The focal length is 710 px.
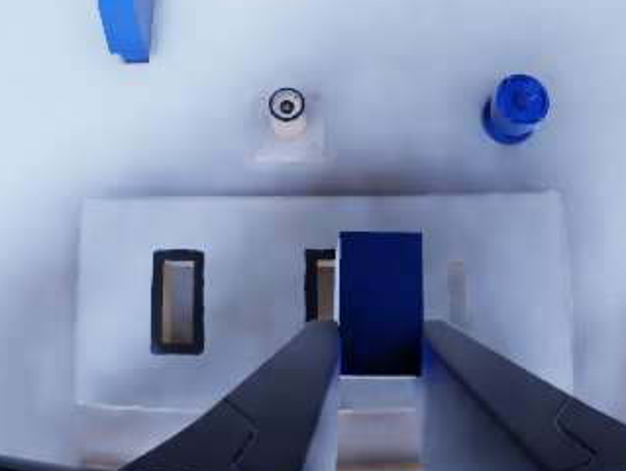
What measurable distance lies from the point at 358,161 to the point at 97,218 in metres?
0.066

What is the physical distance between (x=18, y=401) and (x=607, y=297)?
0.493 feet

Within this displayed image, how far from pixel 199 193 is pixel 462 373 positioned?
0.107 m

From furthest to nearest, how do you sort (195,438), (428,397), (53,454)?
1. (53,454)
2. (428,397)
3. (195,438)

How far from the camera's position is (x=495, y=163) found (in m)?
0.176

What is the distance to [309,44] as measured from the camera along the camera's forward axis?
0.182 meters

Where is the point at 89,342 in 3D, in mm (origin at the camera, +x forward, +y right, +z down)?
(159, -52, 26)

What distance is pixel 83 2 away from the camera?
184 mm

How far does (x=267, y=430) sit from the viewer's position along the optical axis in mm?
66

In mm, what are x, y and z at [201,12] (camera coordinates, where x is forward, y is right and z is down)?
(183, -31, -60)

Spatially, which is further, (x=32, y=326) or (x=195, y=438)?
(x=32, y=326)

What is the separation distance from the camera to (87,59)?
18.1cm

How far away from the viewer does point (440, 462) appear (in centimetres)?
8.7

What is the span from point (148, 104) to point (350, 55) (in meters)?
0.055

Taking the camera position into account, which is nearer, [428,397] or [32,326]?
[428,397]

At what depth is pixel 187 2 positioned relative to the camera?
0.184 m

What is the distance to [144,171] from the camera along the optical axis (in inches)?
6.91
